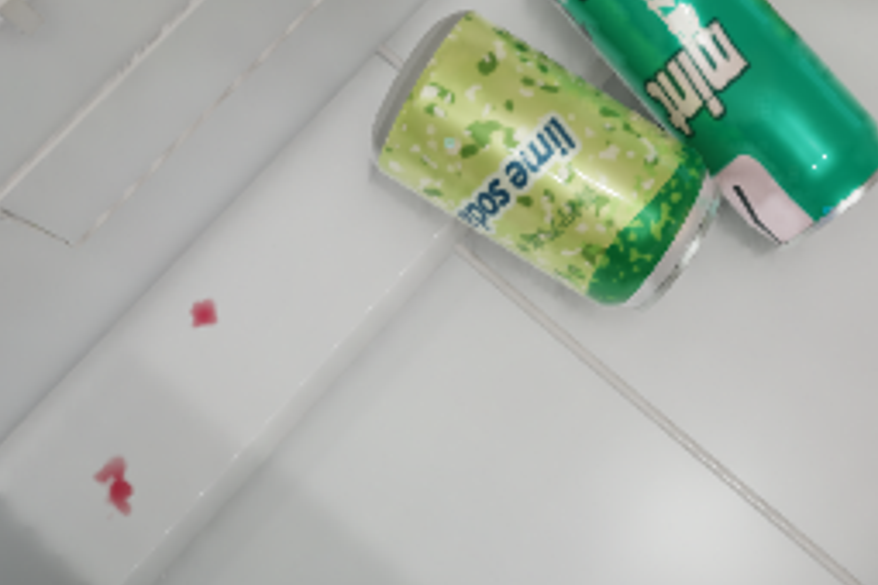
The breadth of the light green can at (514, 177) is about 6.3cm.
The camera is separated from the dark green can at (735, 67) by 31.2cm.
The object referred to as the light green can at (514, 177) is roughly 11.3cm long.
